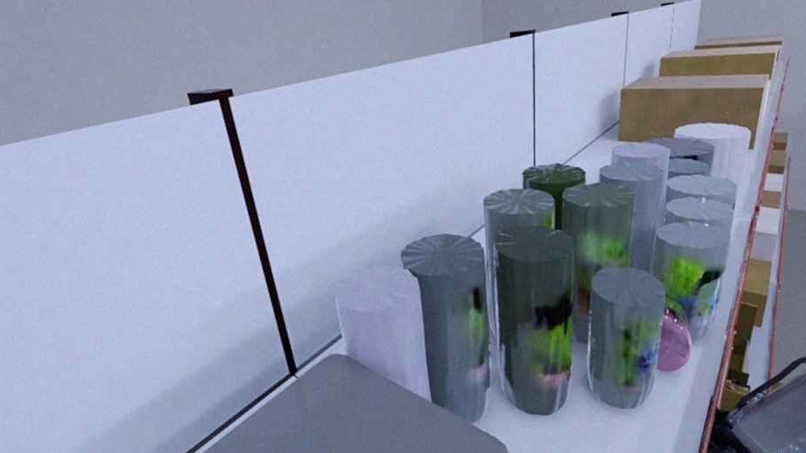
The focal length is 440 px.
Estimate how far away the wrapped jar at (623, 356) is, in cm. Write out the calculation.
Physical span ~ 17.6 cm
Opposite edges: (621, 408), (629, 267)
Span in the image = sqrt((629 - 621)**2 + (408 - 267)**2) = 141 px
Depth = focal length * physical span / span in the image = 440 * 17.6 / 141 = 54.9 cm
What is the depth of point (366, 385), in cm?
42.3
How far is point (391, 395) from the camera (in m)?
0.408
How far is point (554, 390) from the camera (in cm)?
54.7
